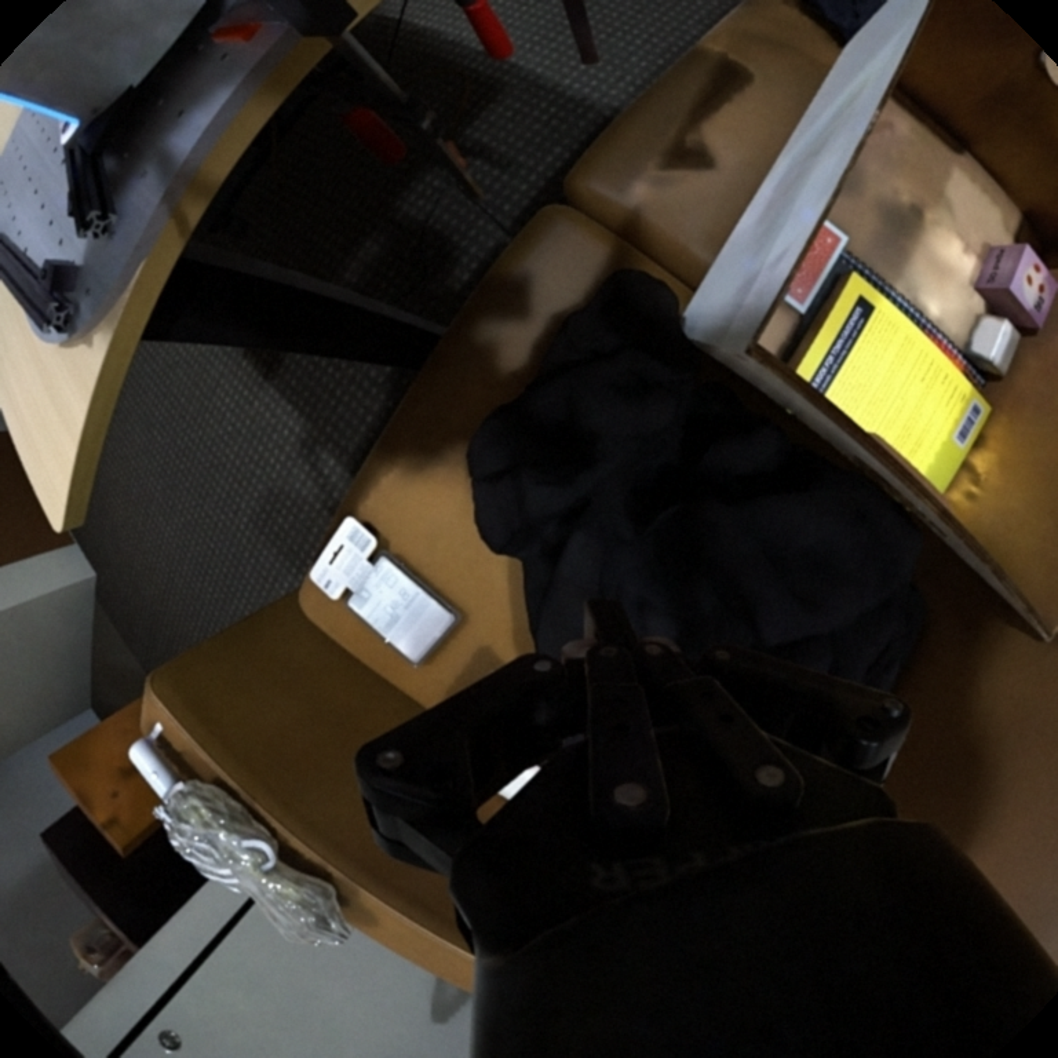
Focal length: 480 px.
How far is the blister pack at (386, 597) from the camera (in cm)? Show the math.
Actual size ≈ 16.8 cm
Edges: (328, 545), (439, 644)
Apparent size = sqrt((439 - 328)^2 + (644 - 545)^2) = 149 px
Depth = focal length * actual size / apparent size = 480 * 16.8 / 149 = 54.1 cm
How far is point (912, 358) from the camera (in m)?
0.322
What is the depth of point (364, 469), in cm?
53.2
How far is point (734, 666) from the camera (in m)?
0.113
